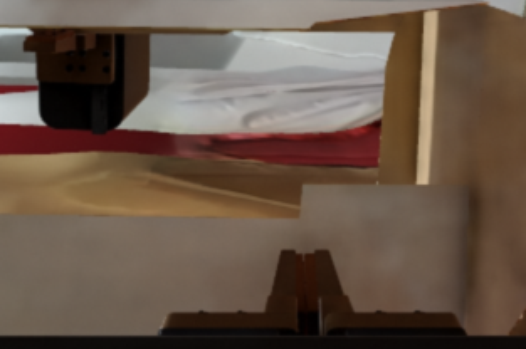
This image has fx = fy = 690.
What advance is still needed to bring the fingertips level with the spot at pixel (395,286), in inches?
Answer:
1.2 inches more.
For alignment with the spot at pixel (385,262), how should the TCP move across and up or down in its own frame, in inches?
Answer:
Shift 1.1 inches right and 0.4 inches down.
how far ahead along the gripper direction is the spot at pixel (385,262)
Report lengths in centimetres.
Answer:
That'd be 3.1 centimetres.
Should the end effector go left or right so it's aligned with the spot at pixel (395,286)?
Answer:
Right, no doubt.
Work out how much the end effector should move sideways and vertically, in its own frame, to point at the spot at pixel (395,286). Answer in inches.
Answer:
The gripper should go 1.3 inches right and 0.8 inches down.
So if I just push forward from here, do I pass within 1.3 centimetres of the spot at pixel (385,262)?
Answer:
no
